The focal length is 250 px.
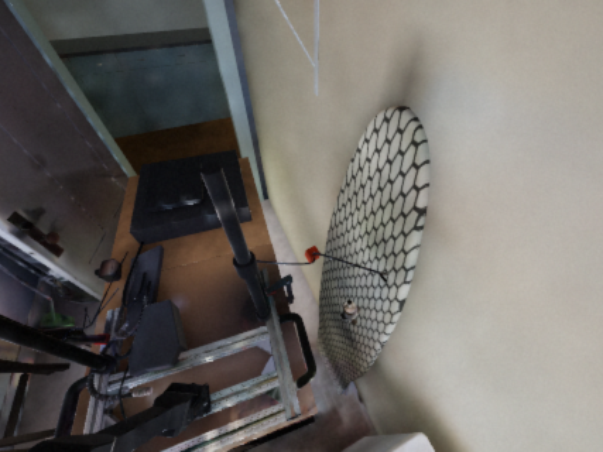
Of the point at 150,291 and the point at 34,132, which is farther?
the point at 34,132

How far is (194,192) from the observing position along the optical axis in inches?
41.51

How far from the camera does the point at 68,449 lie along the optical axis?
1.019 feet

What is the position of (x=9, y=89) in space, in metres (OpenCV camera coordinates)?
(-1.181, -0.557, 1.096)

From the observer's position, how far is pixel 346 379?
3.794 feet

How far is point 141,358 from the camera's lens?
699mm

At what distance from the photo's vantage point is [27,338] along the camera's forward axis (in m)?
0.510

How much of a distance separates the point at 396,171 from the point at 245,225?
0.749 meters

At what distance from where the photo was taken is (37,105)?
47.56 inches

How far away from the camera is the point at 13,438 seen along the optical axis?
1.202m

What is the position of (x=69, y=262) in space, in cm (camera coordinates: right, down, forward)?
(-111.0, 17.4, 128.6)

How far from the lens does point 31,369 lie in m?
1.391

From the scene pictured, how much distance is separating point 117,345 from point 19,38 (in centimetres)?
137.8

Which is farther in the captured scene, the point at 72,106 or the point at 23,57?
the point at 72,106

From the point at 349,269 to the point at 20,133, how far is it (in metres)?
1.455

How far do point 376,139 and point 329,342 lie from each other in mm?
1073

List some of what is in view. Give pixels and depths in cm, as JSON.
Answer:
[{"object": "black rectangular box", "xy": [170, 191], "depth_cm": 106.4}]

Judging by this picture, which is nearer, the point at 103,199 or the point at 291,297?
the point at 291,297
